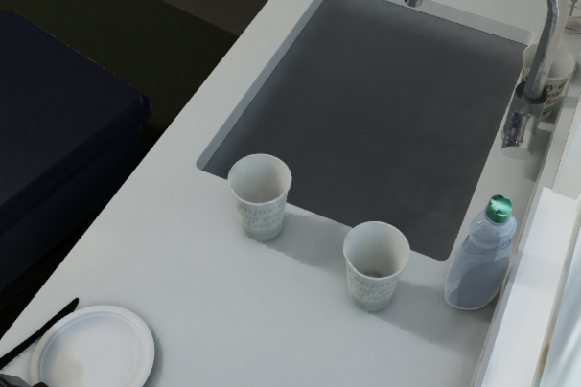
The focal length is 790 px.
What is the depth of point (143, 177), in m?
1.217
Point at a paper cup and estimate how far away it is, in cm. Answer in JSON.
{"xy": [368, 286], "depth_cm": 102.4}
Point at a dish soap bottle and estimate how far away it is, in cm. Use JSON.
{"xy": [490, 255], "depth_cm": 99.8}
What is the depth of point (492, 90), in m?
1.457
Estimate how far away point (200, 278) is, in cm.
110.7
